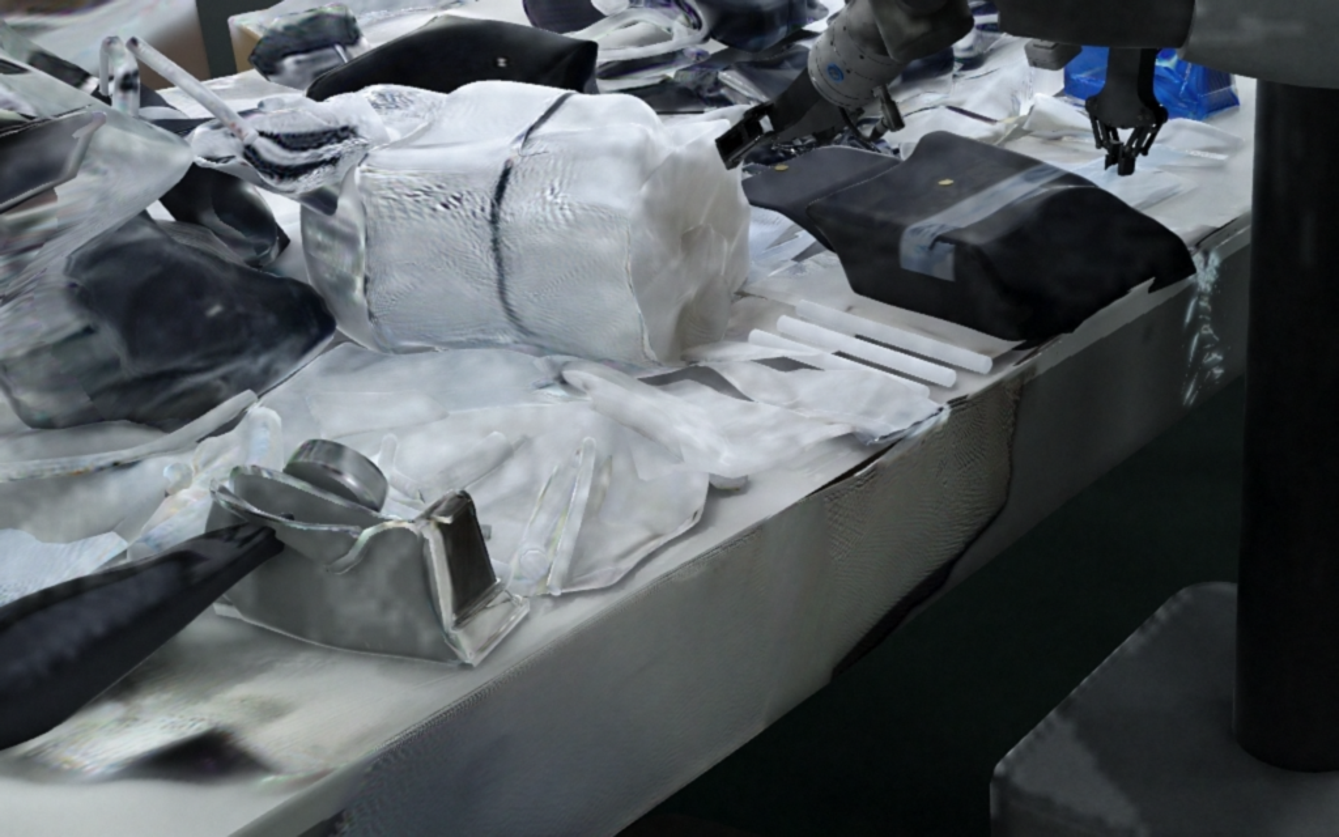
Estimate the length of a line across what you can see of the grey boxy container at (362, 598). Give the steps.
Physical size ~ 10.0 cm
Edge pixels: (356, 652), (373, 510)
Size in pixels = sqrt((373 - 356)**2 + (652 - 510)**2) = 143 px
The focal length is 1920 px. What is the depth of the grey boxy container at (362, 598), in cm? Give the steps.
Depth = focal length * physical size / size in pixels = 1920 * 10.0 / 143 = 134.3 cm
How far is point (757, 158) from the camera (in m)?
2.180
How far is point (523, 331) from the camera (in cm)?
166.4
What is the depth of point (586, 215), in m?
1.602
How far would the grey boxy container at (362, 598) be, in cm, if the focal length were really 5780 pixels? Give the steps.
Depth = focal length * physical size / size in pixels = 5780 * 10.0 / 143 = 404.2 cm
